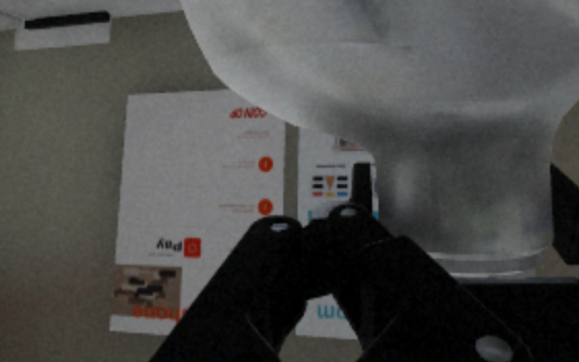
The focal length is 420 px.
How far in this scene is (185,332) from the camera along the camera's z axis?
8.6 cm

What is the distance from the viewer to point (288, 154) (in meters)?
0.990

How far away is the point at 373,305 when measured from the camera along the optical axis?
0.317ft

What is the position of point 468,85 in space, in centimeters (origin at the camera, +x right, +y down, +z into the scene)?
(4.6, -2.4, 9.6)

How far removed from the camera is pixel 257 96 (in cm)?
11.7

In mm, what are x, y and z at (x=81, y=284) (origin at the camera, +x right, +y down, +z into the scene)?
(-483, 231, 1190)

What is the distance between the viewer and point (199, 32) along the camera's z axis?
116 millimetres

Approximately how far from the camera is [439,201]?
0.390 ft

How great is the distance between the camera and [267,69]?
0.343 ft

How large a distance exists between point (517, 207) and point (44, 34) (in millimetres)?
1077

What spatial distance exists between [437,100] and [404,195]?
39mm

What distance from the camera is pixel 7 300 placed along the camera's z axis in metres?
1.272

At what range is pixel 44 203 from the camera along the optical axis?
123.9 centimetres

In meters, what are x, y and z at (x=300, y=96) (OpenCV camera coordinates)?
(0.004, -0.023, 0.106)
